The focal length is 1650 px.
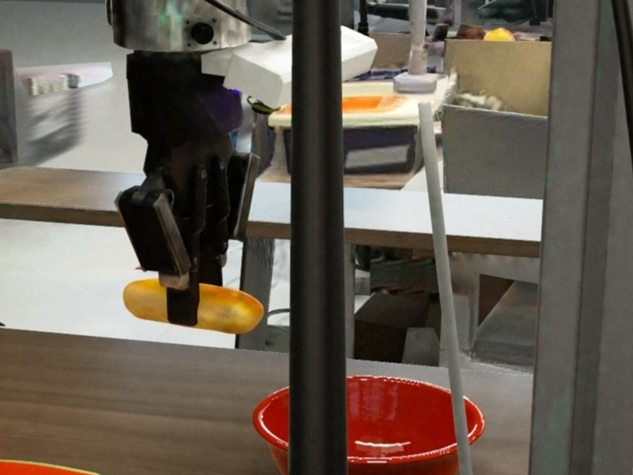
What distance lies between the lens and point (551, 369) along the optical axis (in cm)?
61.6

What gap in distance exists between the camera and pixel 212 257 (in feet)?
3.596

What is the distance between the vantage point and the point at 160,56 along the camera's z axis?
3.349 feet

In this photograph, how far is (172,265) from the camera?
3.407 feet

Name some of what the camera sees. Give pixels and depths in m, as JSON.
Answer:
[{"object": "yellow bread roll", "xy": [213, 309], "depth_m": 1.072}]

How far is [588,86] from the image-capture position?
585mm

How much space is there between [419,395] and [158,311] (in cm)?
22.0

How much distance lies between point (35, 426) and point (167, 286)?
0.258m

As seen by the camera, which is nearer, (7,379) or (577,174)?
(577,174)

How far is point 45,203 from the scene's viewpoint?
4.571ft

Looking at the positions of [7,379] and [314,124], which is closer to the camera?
[314,124]

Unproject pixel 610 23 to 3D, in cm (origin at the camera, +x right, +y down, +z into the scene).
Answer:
(10.5, -7.6, 58.9)

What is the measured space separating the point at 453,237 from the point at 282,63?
369 mm

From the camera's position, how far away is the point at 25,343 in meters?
1.447

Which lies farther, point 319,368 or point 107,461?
point 107,461

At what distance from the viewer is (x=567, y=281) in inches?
23.84

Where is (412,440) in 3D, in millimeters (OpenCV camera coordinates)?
(69, 147, 1197)

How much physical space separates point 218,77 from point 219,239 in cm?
12.0
